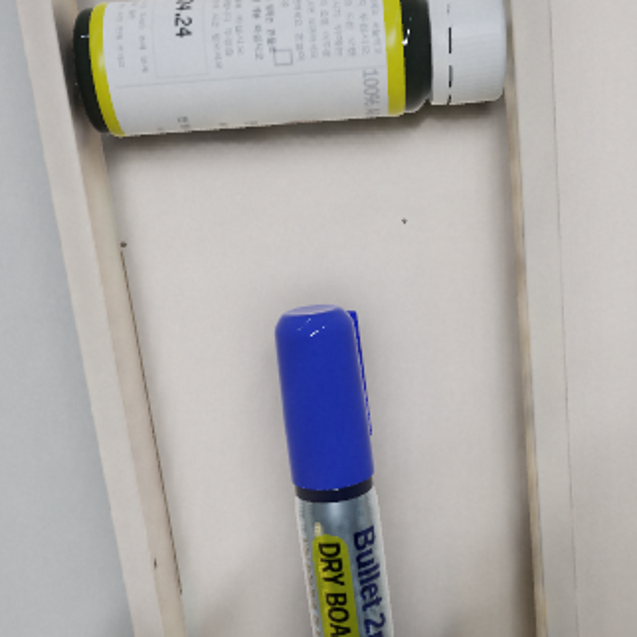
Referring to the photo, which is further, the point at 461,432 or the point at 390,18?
the point at 461,432

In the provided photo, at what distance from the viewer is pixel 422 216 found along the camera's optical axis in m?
0.212

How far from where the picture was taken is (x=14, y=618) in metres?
0.236

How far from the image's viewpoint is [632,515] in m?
0.223

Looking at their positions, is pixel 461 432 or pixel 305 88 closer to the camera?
pixel 305 88

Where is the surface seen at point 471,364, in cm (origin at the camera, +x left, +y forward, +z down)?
(-3.4, 21.8, 1.0)

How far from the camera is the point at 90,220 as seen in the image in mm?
188

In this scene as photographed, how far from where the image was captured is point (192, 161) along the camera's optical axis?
212mm

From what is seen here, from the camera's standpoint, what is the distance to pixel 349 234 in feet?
0.700

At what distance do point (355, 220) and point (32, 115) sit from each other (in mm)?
70

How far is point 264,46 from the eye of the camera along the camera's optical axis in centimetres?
18.3

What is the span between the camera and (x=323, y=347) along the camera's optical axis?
19.9 cm

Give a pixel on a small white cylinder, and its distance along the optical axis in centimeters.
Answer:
(184, 54), 18.3 centimeters

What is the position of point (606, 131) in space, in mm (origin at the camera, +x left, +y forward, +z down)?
(-60, 208, -39)

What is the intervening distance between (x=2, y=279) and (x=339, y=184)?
76 mm

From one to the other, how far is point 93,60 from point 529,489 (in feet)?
0.417

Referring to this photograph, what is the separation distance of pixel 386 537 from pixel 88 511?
0.069 m

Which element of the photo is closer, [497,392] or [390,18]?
[390,18]
